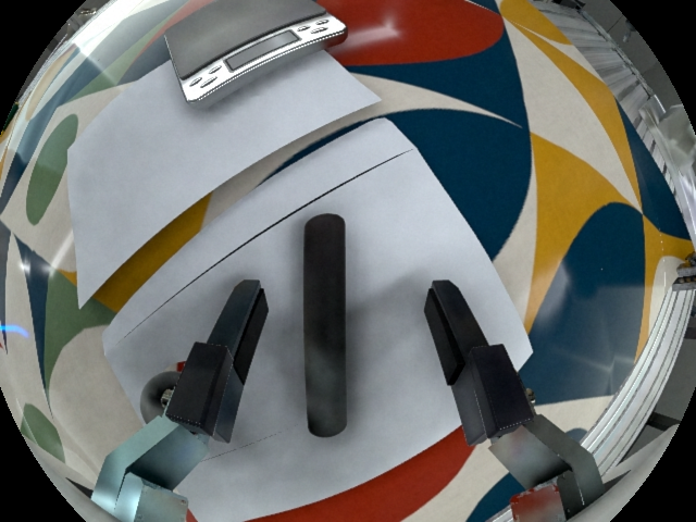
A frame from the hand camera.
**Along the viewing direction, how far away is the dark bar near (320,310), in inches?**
That's 3.4 in.

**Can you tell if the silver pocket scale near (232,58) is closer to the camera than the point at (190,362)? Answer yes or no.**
no

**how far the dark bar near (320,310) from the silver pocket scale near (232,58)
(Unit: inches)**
About 5.7 in.

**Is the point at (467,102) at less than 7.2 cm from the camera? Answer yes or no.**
no

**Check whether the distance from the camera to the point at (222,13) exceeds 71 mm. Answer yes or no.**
yes

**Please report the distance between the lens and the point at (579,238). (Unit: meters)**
It's roughly 0.112 m from the lens.

